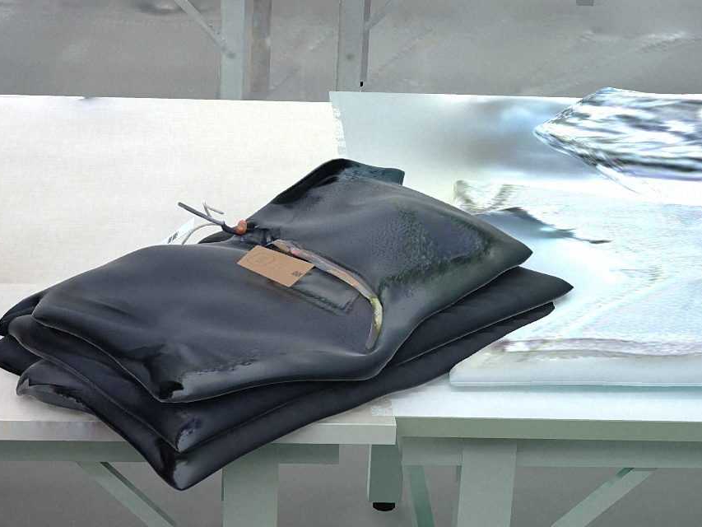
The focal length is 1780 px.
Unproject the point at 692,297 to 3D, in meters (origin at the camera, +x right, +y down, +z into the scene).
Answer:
(0.428, 0.043, 2.228)

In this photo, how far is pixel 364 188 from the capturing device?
2345 millimetres

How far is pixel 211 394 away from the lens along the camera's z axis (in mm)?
1885

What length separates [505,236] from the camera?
7.365 ft

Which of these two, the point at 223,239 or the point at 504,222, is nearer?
the point at 223,239

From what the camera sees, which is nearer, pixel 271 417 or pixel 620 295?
pixel 271 417

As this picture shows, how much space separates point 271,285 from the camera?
2.11m

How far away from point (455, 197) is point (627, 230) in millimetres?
272

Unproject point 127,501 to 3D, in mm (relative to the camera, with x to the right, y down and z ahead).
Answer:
(-258, 275, 2054)

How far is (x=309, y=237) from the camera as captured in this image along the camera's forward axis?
7.318ft

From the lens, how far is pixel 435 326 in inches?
82.31

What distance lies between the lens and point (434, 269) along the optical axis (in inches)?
84.18

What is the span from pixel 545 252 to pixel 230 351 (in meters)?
0.60

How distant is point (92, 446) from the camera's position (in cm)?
201.6

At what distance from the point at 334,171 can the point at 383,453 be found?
1.01 metres

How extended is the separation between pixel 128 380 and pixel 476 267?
1.568ft
